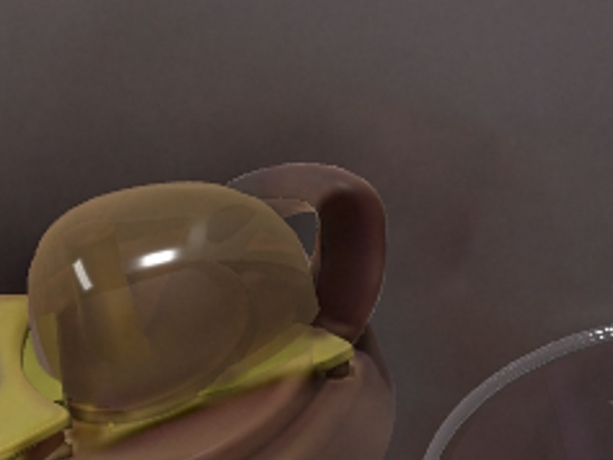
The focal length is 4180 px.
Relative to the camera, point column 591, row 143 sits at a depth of 92.9 cm.
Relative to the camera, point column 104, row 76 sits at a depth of 90.5 cm.
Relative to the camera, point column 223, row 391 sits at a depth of 87.9 cm.
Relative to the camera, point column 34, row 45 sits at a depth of 89.8 cm.
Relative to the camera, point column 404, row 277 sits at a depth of 94.6 cm.
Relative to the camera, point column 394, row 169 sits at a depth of 92.8 cm.
